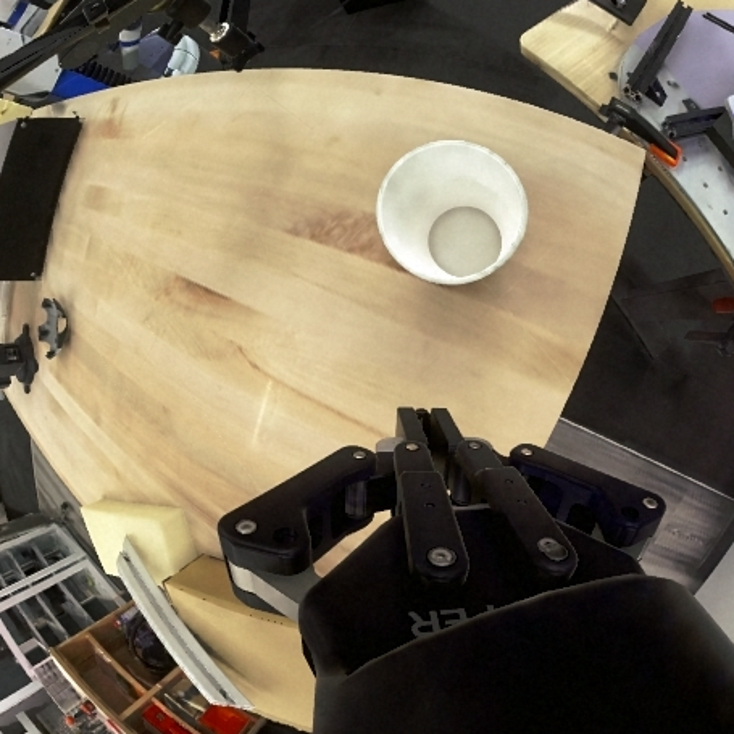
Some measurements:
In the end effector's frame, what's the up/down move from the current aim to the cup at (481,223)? 109mm up
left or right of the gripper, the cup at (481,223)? Right
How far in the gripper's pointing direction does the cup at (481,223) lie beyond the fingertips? About 142mm
